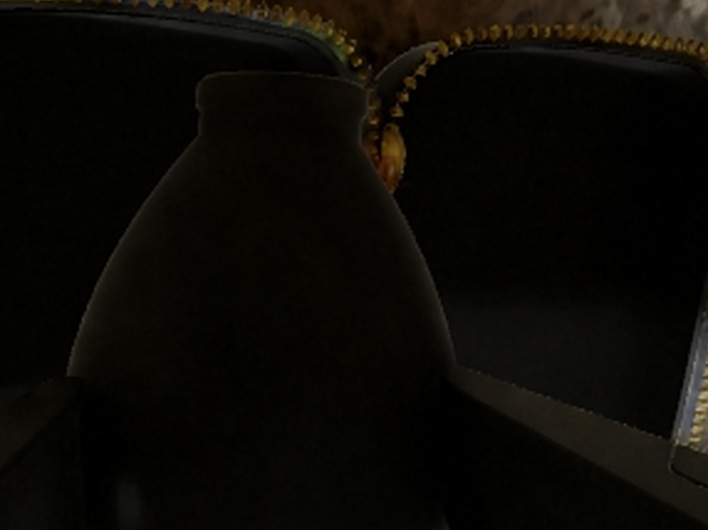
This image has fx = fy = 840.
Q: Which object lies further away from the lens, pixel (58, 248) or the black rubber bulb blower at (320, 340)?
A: pixel (58, 248)
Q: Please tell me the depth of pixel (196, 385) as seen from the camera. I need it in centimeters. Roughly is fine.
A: 9 centimeters
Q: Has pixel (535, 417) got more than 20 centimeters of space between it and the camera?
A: no
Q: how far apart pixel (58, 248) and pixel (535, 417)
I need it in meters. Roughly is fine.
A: 0.11 meters
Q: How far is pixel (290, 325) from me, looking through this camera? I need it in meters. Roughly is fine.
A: 0.09 meters
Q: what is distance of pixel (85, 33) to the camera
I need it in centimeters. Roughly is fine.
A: 16 centimeters
